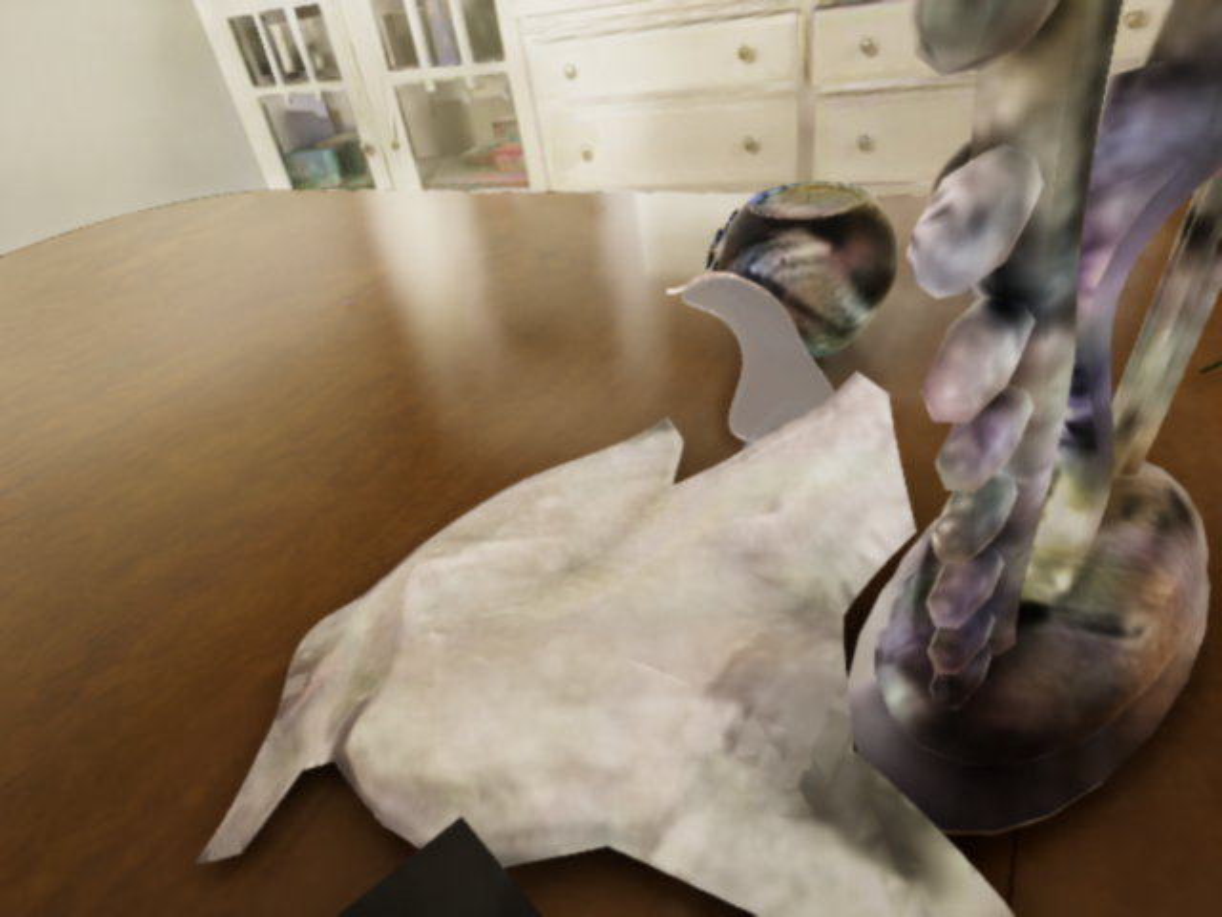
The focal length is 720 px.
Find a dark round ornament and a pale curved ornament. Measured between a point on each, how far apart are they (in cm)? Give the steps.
Dark round ornament: pixel (839, 256), depth ≈ 23.7 cm
Pale curved ornament: pixel (760, 398), depth ≈ 21.4 cm
Gap in the image plane ≈ 5.7 cm
Depth gap = 23.7 − 21.4 = 2.3 cm
Total distance = √(gap in the image plane² + depth gap²) = √(5.7² + 2.3²) = 6.1 cm
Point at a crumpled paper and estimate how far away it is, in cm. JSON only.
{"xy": [617, 589], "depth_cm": 15.4}
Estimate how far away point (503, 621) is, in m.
0.158
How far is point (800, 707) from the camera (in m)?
0.125
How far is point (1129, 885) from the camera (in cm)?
12.0
